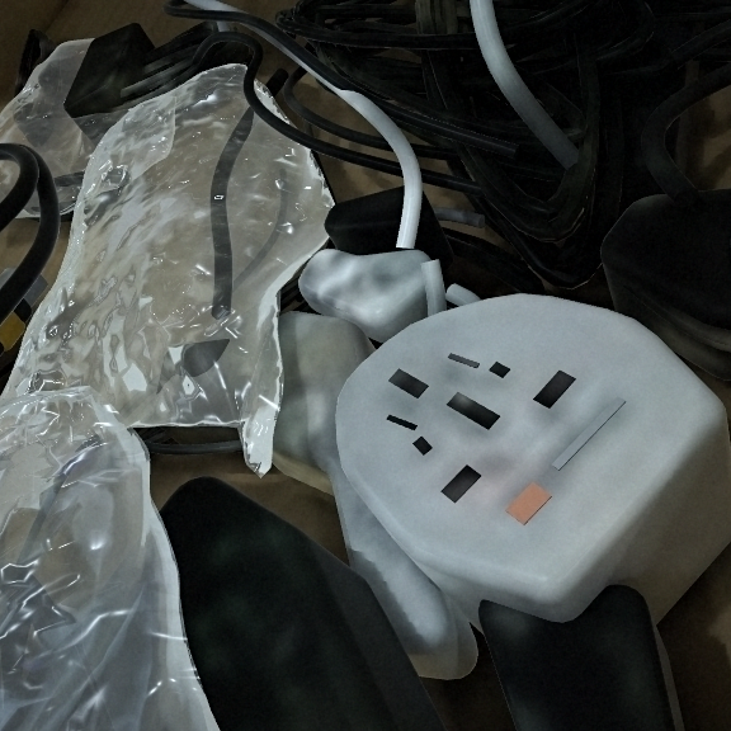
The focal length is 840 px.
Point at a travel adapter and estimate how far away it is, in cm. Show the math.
Position in the image: (501, 419)
Opposite edges: (418, 321), (677, 600)
Size in pixels = sqrt((677 - 418)**2 + (600 - 321)**2) = 381 px
Real size ~ 6.9 cm
Depth = focal length * real size / size in pixels = 840 * 6.9 / 381 = 15.2 cm
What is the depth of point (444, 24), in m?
0.227
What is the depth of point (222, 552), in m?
0.148
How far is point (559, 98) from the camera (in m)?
0.187
